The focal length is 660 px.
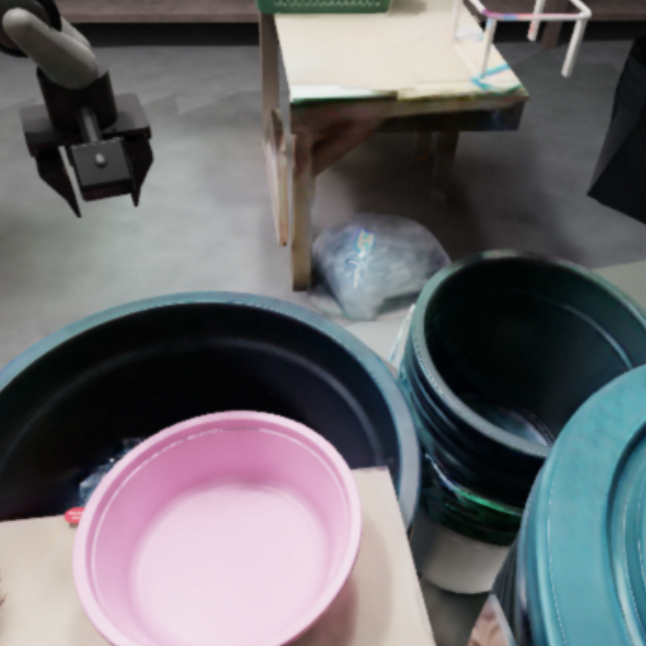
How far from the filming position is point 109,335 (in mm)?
910

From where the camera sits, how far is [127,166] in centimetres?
54.2

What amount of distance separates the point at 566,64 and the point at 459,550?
3.319ft

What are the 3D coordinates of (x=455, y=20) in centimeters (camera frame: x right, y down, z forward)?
(29.4, -67.2, 142.4)

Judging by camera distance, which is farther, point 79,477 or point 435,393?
point 79,477

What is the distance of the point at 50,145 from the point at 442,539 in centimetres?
77.1

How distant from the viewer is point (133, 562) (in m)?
0.645

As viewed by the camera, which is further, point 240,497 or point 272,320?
point 272,320

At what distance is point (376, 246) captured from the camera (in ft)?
5.169

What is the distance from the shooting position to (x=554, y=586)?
42.1cm

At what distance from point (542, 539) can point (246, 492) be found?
34.3 centimetres

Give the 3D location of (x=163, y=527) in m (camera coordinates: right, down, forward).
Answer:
(-0.157, 0.204, 0.675)

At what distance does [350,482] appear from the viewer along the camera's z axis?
0.616 meters

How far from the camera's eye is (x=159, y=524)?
2.222 feet

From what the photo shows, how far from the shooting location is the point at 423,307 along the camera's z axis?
855 mm

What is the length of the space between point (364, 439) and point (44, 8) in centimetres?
58.9
